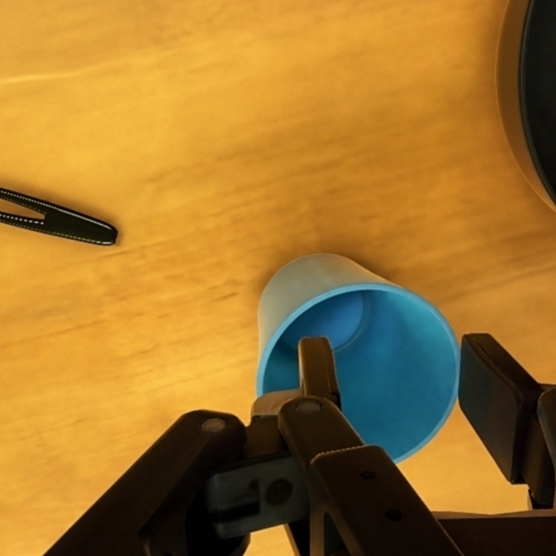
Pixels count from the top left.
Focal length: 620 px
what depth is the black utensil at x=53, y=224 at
275 mm
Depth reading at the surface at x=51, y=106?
266 mm
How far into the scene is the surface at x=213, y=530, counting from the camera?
115 mm
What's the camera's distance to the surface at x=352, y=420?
267 mm
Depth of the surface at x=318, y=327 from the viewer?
309 mm
